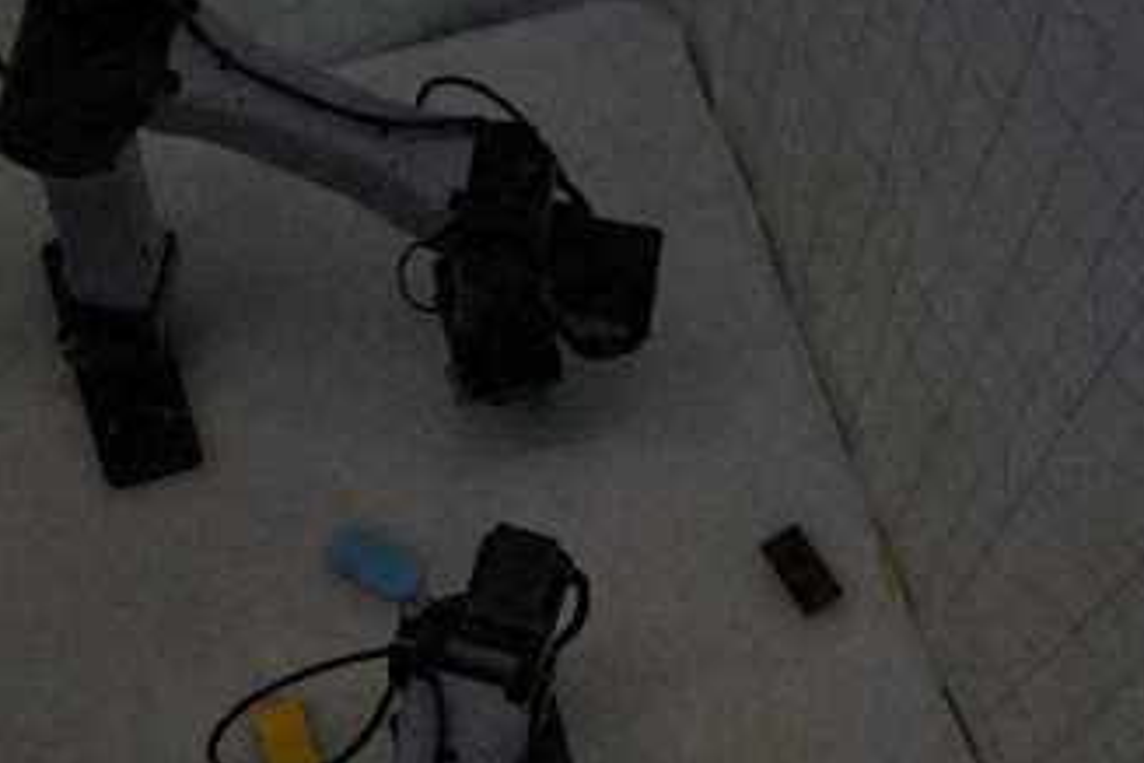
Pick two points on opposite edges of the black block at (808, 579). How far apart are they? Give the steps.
Real size ≈ 6.4 cm
Edge pixels: (778, 535), (827, 608)
Size in the image = sqrt((827 - 778)^2 + (608 - 535)^2) = 88 px
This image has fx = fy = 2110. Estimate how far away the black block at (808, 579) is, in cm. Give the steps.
Depth = focal length * real size / size in the image = 2110 * 6.4 / 88 = 153.5 cm
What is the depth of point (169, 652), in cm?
145.4
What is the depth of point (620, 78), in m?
1.647
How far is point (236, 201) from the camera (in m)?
1.576
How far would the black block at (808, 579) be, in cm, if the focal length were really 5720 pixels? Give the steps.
Depth = focal length * real size / size in the image = 5720 * 6.4 / 88 = 416.0 cm
